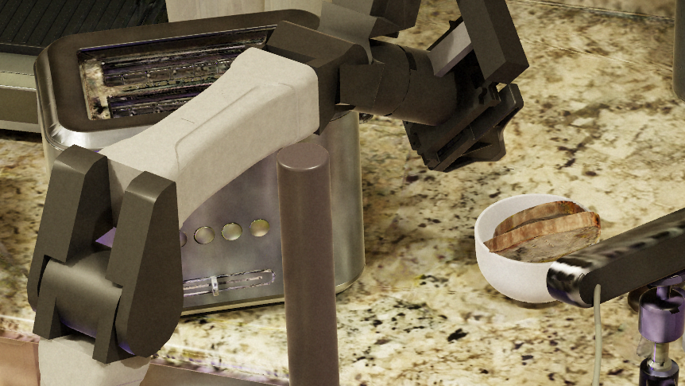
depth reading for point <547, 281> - 172 cm
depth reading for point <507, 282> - 220 cm
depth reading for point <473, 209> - 235 cm
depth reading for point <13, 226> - 236 cm
